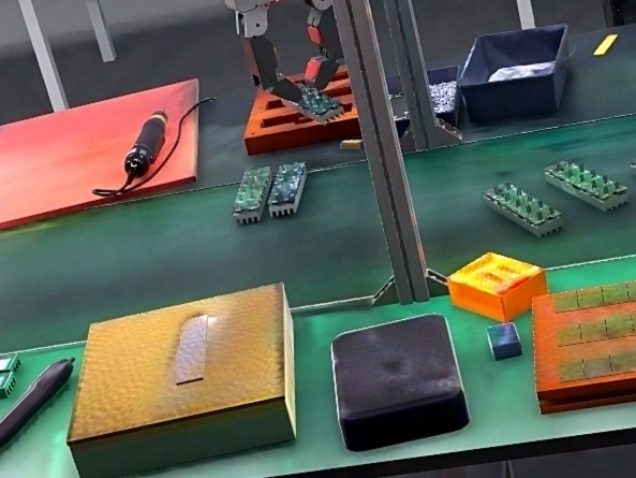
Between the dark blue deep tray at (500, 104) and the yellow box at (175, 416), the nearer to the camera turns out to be the yellow box.
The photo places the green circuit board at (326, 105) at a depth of 2.7 m.
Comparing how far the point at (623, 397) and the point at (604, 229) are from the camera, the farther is the point at (604, 229).
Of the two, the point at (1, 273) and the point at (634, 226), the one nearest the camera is the point at (634, 226).
